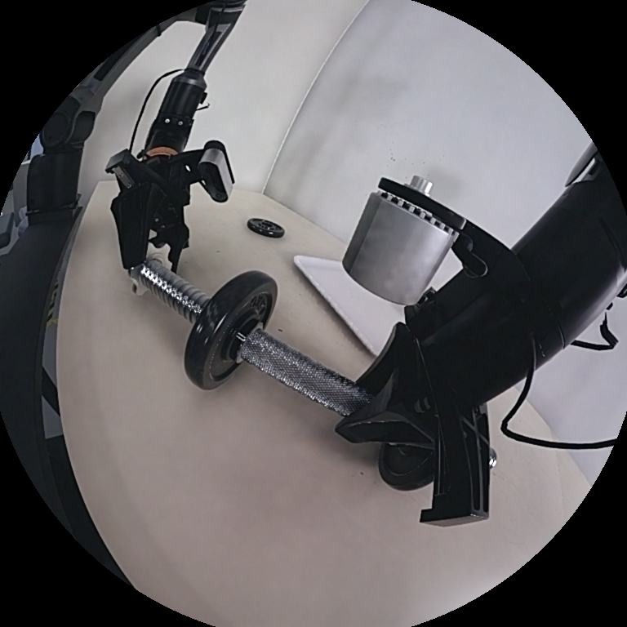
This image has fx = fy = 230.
Let me know the depth of pixel <203, 131>. Report lengths in centimetres. A rough figure will do.
Answer: 56
Calculate the distance from pixel <441, 328> to the silver dumbbell bar at <282, 370>. Report lengths in centimetres. A rough figure will do.
Answer: 9
Please tell me the depth of the black plate at <237, 309> as seen from the camera. Report lengths in centimetres. A rough figure will do.
Answer: 12
Who's closer to the camera, the silver dumbbell bar at <282, 370> or pixel <470, 454>?
Answer: pixel <470, 454>
For this image, determine the depth of pixel <174, 219>. Report lengths in centimetres. A rough figure will do.
Answer: 20
